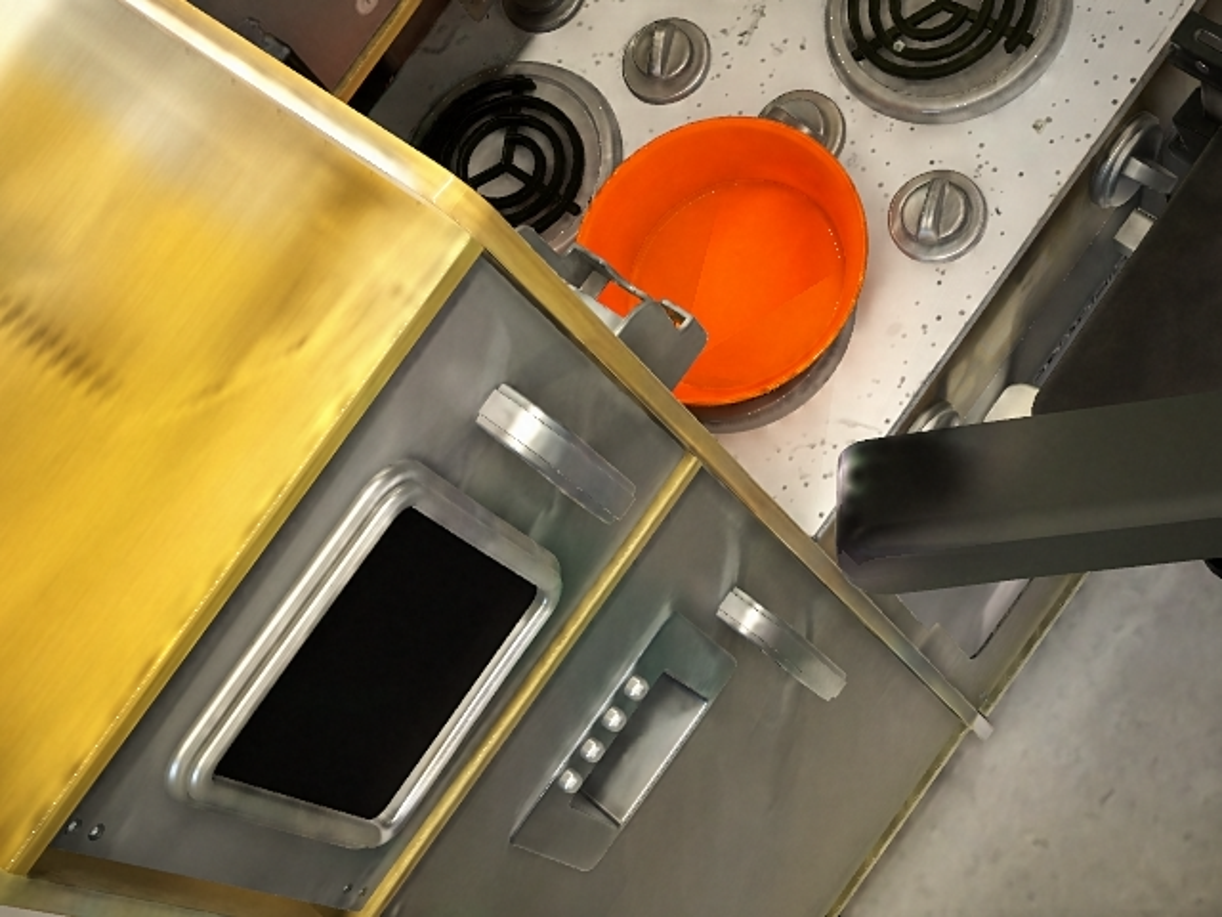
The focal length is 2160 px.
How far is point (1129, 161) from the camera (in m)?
1.15
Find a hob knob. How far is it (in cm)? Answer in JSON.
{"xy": [930, 209], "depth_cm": 112.5}
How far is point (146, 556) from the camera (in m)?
0.72
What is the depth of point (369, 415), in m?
0.74
